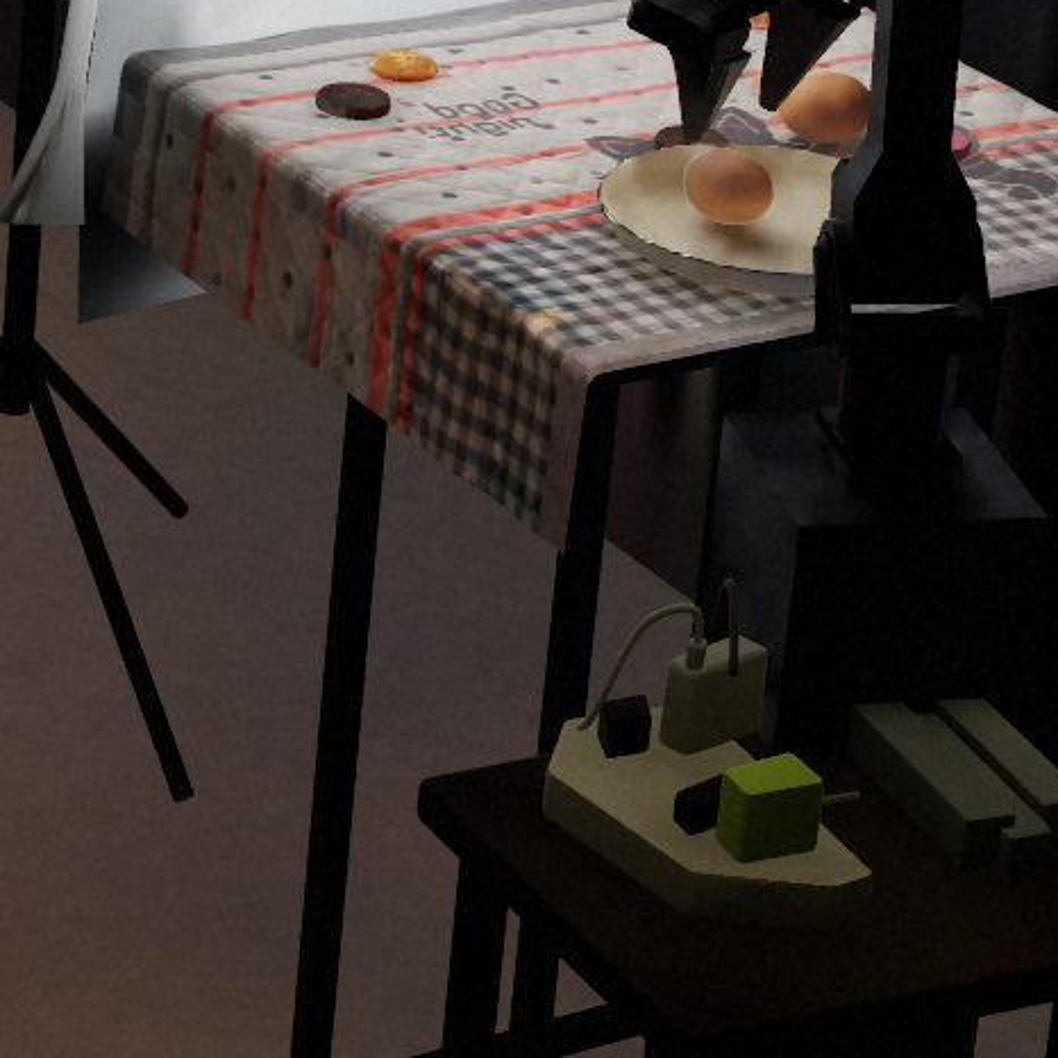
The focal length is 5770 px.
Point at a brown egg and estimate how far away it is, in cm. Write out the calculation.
Pixel: (718, 191)
Edges: (683, 186), (774, 186)
Apparent span = 774 − 683 = 91 px
Physical span ≈ 5.4 cm
Distance = focal length × physical span / apparent span = 5770 × 5.4 / 91 = 342.4 cm
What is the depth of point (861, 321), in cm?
305.8
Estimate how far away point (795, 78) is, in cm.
339.6
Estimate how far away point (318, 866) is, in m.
3.691
